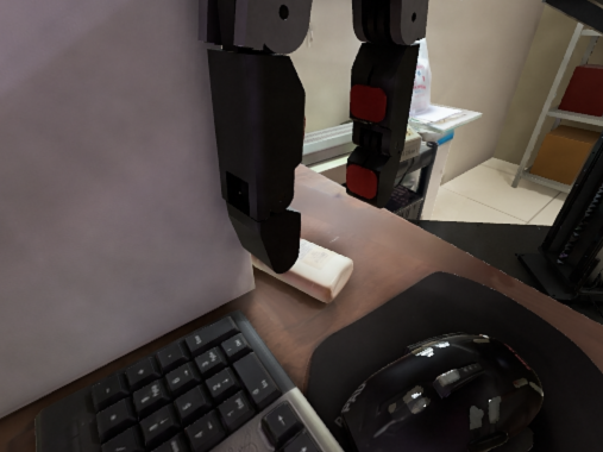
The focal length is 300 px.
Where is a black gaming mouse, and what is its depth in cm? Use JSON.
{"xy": [446, 418], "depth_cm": 16.4}
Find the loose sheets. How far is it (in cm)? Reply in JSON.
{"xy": [431, 114], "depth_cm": 117.8}
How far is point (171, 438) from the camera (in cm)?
16.5
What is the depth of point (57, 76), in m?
0.14
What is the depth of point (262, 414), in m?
0.18
